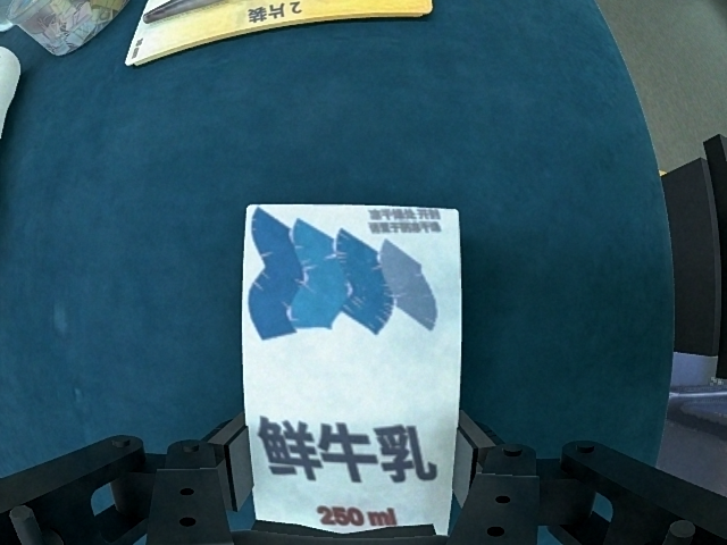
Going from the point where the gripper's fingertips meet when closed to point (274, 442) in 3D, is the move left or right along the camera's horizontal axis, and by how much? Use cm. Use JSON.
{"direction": "left", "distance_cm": 2.4}

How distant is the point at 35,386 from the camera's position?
0.134m

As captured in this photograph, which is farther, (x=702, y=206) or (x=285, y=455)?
(x=702, y=206)

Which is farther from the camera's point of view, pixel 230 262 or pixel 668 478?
pixel 230 262

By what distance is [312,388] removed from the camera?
9.3 centimetres

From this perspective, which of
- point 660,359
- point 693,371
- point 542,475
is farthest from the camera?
point 693,371

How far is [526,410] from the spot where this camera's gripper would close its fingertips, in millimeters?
81

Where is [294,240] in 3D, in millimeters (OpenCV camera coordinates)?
(-20, -9, 97)

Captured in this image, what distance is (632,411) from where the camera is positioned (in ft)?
0.431

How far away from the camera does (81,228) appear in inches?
5.58

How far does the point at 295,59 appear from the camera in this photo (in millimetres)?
149

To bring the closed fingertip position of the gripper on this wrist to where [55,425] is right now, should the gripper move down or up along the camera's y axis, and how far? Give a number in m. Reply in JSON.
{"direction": "down", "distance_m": 0.035}

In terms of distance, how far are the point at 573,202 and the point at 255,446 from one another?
169mm

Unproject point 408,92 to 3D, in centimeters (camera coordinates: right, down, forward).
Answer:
(2.2, -8.6, 14.6)

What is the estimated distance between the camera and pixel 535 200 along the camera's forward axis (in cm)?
14.1

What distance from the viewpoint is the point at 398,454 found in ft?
0.300

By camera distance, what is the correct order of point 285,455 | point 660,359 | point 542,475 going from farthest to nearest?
point 660,359
point 285,455
point 542,475

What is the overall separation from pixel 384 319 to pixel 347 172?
0.247 ft

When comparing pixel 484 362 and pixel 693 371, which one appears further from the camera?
pixel 693 371

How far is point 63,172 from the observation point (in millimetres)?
145

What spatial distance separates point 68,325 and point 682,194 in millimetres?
416

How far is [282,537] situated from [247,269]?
7.3 centimetres

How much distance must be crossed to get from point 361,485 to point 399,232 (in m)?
0.079

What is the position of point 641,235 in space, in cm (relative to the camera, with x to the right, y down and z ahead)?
(15.0, -2.0, 14.0)

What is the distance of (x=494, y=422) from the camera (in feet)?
0.435

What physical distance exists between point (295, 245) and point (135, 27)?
8.77 inches

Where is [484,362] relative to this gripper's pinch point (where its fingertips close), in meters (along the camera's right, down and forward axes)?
(0.055, -0.021, 0.025)
